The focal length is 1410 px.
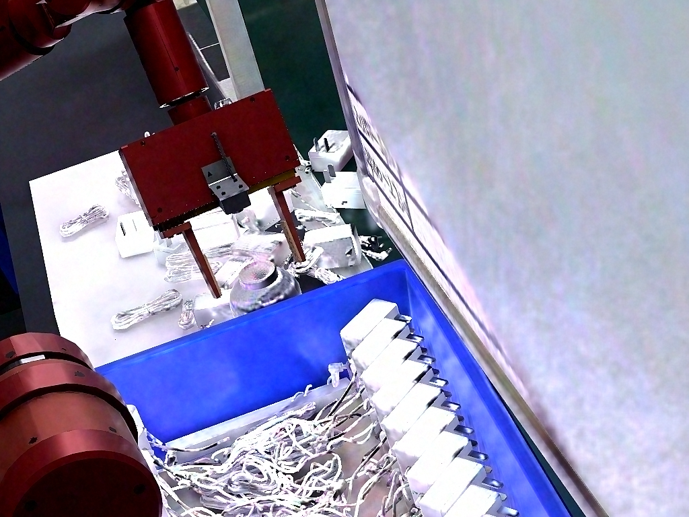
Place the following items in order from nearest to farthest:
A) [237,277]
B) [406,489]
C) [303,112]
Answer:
1. [406,489]
2. [237,277]
3. [303,112]

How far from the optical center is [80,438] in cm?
51.3

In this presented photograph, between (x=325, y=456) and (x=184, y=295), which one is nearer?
(x=325, y=456)

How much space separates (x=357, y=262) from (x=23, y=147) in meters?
0.635

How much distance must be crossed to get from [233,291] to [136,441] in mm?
692

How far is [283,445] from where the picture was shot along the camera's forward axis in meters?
1.153

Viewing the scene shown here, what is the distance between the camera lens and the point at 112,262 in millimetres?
1542

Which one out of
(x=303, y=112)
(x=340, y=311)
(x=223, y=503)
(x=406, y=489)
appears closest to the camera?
(x=406, y=489)

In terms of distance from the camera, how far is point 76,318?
57.56 inches

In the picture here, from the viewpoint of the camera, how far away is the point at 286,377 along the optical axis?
1.241 metres

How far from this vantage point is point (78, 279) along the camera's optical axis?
1.527 metres

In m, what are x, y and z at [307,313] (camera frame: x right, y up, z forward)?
(-0.032, -0.047, 1.221)

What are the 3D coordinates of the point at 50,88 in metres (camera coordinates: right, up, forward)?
(-0.415, 0.240, 1.997)

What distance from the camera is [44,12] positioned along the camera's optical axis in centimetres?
124.1

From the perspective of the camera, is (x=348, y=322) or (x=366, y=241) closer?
(x=348, y=322)

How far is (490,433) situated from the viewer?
1046 mm

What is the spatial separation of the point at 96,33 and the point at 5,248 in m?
0.947

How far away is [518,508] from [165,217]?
410mm

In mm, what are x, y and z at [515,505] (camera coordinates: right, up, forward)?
(124, -179, 1023)

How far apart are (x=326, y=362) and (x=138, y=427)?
0.180m

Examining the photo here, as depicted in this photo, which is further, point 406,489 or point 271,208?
point 271,208

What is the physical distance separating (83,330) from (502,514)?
0.596 metres

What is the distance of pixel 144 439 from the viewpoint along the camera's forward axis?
1165mm
